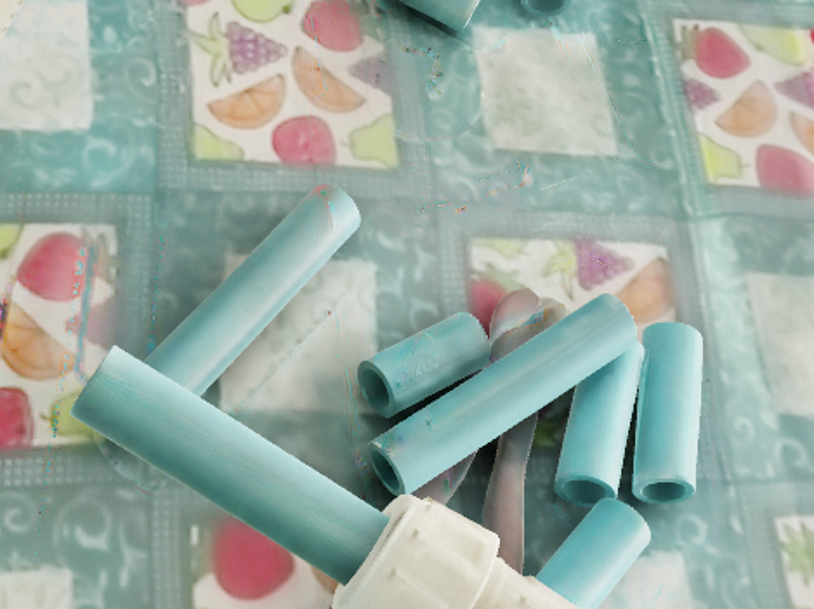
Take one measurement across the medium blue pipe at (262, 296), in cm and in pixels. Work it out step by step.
Actual span ≈ 2.1 cm
Opposite edges: (235, 269), (278, 312)
Apparent span = √((278 - 235)² + (312 - 269)²) = 61 px
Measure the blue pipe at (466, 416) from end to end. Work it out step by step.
Actual span ≈ 10.3 cm
Opposite edges: (378, 475), (629, 311)
Apparent span = √((629 - 378)² + (475 - 311)²) = 300 px
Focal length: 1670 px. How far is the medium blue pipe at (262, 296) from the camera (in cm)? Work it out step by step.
Depth = focal length · actual span / apparent span = 1670 · 2.1 / 61 = 57.5 cm
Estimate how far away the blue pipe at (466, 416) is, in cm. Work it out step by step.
Depth = focal length · actual span / apparent span = 1670 · 10.3 / 300 = 57.3 cm
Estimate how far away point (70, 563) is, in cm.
51.9
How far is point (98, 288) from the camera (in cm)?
56.8
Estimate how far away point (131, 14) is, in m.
0.629
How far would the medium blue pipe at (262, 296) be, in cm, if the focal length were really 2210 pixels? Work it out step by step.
Depth = focal length · actual span / apparent span = 2210 · 2.1 / 61 = 76.1 cm
